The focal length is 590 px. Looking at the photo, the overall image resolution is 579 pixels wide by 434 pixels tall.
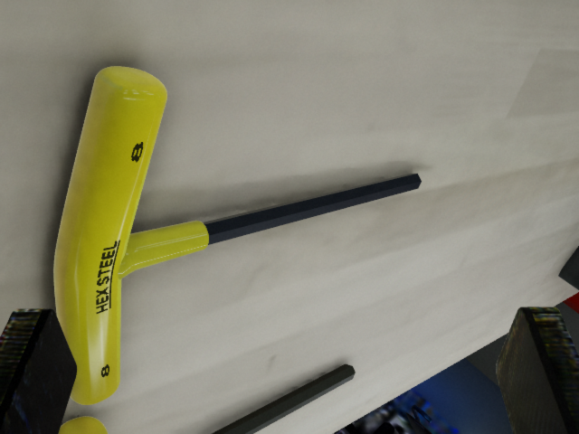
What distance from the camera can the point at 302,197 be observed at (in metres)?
0.260

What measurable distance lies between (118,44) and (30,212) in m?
0.057

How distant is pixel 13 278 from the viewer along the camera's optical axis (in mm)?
186

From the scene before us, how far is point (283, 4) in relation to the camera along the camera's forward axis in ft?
0.629

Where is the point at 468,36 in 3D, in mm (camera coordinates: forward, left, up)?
(270, -82, 83)

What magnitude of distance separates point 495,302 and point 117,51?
0.472 metres

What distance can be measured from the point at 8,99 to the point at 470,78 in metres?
0.219

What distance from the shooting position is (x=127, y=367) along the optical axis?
0.818ft

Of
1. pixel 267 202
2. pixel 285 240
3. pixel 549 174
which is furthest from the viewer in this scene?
pixel 549 174

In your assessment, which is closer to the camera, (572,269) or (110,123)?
(110,123)

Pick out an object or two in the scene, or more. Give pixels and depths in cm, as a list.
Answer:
- yellow handled hex key (91,300): 18.8 cm

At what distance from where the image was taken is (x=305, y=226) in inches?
10.80

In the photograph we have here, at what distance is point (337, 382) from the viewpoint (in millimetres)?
382

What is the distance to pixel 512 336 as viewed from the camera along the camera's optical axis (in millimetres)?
111

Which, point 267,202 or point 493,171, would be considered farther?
point 493,171

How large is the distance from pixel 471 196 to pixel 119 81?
27.5 cm

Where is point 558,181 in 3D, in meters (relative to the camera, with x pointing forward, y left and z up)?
(0.468, -0.214, 0.028)

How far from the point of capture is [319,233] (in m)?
0.286
